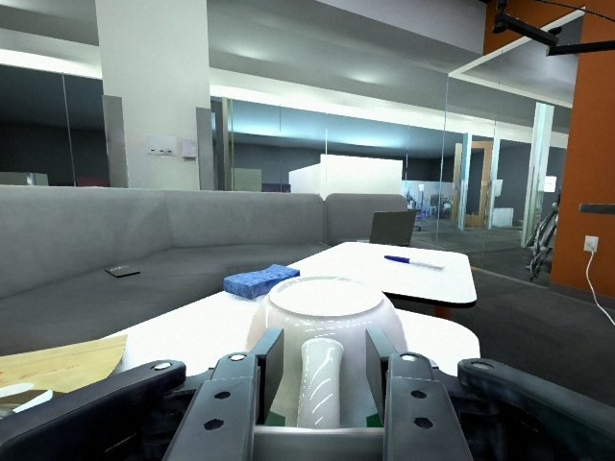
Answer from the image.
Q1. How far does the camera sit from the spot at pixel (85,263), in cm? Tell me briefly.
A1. Estimated at 115.7 centimetres.

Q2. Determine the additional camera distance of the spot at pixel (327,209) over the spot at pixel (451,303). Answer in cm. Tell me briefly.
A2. Depth difference is 160.7 centimetres.

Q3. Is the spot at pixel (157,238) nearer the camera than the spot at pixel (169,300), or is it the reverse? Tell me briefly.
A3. Pretty sure it's the spot at pixel (169,300).

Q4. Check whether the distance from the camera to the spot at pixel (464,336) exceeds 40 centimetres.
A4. no

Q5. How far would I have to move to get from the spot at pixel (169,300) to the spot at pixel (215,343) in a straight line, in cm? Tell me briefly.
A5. Straight line: 67.9 centimetres.

